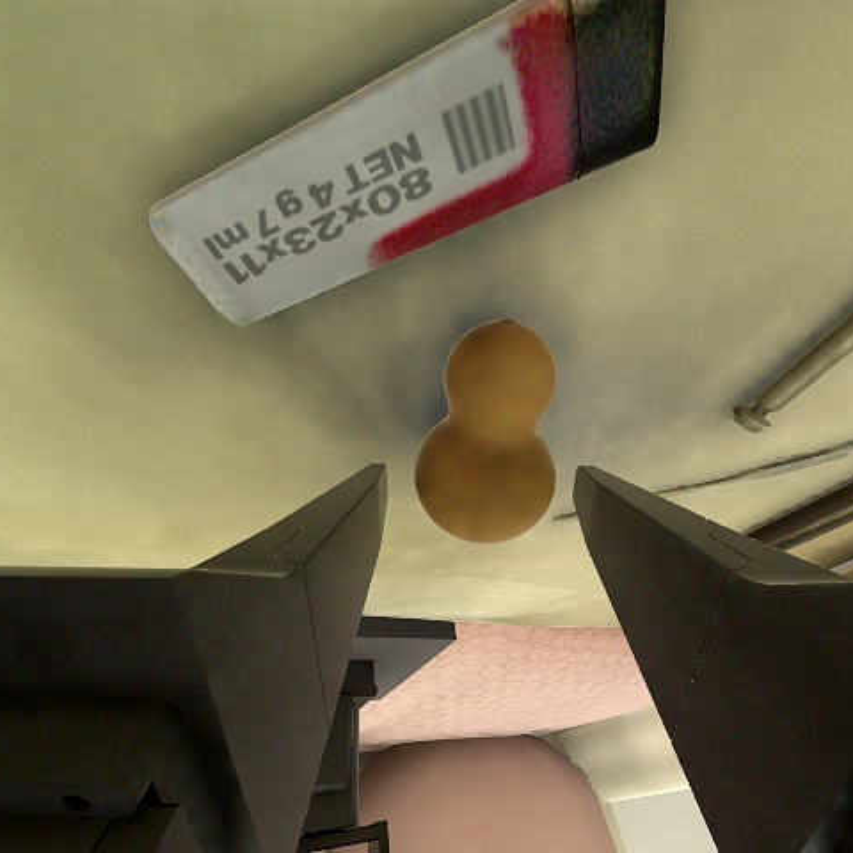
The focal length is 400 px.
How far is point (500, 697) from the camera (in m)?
0.58
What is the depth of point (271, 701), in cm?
5.0
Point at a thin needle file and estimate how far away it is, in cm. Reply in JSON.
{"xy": [788, 466], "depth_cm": 14.4}
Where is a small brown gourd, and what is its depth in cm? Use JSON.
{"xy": [491, 411], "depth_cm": 7.8}
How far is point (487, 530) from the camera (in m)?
0.09
